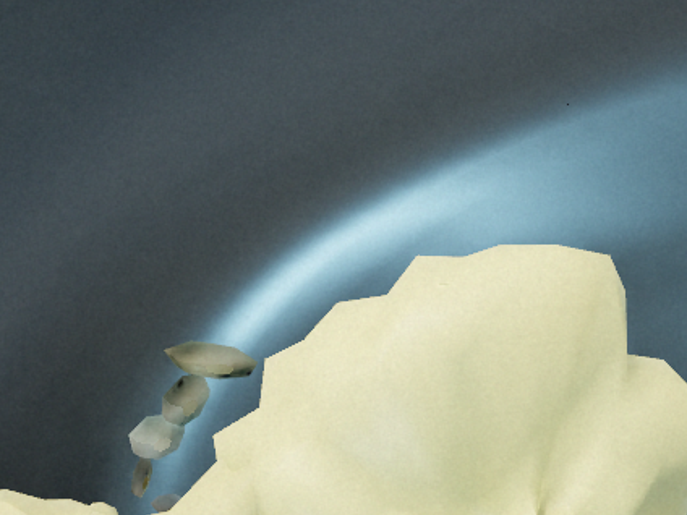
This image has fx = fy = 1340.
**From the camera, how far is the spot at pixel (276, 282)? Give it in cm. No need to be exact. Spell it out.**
Twenty centimetres.

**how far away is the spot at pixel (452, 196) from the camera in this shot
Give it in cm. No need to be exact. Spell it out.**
Twenty centimetres.

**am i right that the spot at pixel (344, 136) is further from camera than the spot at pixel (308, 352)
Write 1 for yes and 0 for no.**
1

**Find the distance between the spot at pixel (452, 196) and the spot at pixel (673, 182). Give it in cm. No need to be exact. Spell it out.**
Three centimetres.

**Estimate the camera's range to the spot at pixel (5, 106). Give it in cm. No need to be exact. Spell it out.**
Fifteen centimetres.

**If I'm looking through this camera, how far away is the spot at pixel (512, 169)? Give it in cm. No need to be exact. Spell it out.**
Nineteen centimetres.

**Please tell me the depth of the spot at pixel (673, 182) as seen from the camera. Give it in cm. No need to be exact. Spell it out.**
Twenty centimetres.

